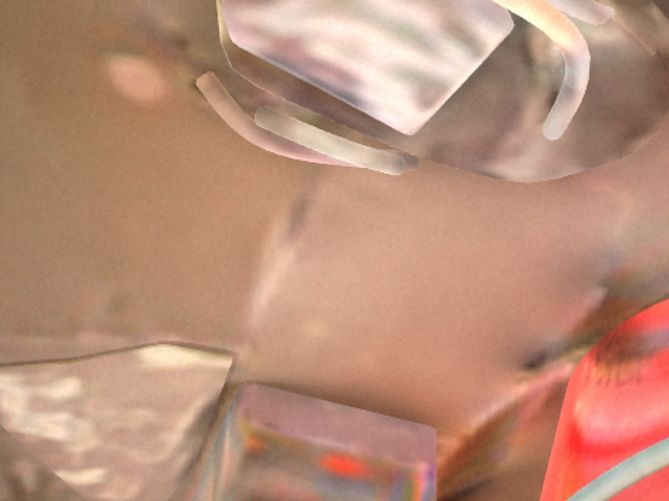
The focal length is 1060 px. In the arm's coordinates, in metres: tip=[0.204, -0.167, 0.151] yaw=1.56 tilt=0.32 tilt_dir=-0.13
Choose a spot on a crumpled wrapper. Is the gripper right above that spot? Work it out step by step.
Crumpled wrapper: at (101, 434)
Going straight down, the gripper lands at: (432, 74)
Offset right in the image ~ -0.084 m
Offset up in the image ~ -0.146 m
Image right, in the arm's axes = (cos(yaw), sin(yaw)) = (cos(1.56), sin(1.56)) = (0.011, 1.000)
Image up, in the arm's axes = (-sin(yaw), cos(yaw)) = (-1.000, 0.011)
Move = offset right * image right + offset up * image up = -0.084 * (0.011, 1.000) + (-0.146) * (-1.000, 0.011) = (0.145, -0.086) m
New position = tip + move = (0.204, -0.167) + (0.145, -0.086) = (0.349, -0.253) m
Distance to move = sqrt(0.145**2 + (-0.086)**2) = 0.169 m
Lined up (within 0.02 m)? 0.169 >= 0.02, so no
